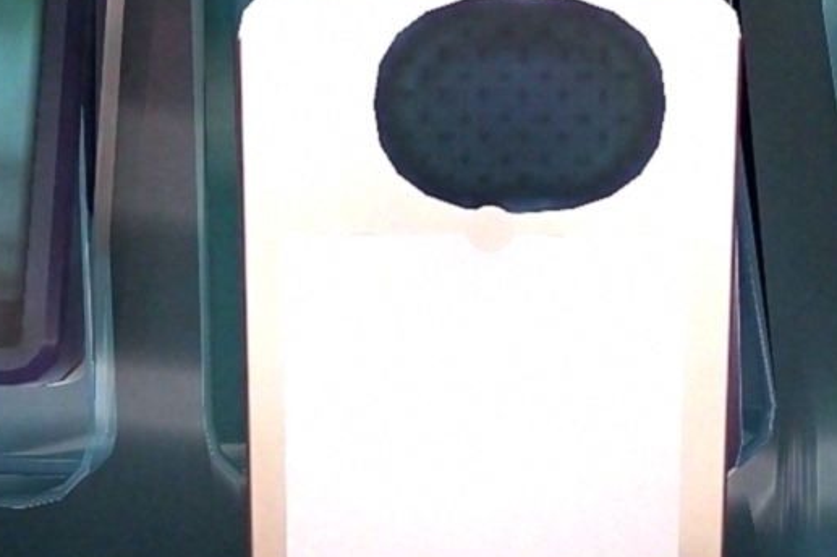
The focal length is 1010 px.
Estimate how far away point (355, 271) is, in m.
0.108
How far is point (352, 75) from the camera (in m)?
0.105
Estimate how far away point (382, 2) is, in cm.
10.4
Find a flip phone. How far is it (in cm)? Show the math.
Pixel: (441, 211)
Edges: (244, 355), (731, 355)
Apparent size = 731 − 244 = 487 px
Real size ≈ 5.2 cm
Depth = focal length × real size ÷ apparent size = 1010 × 5.2 ÷ 487 = 10.8 cm
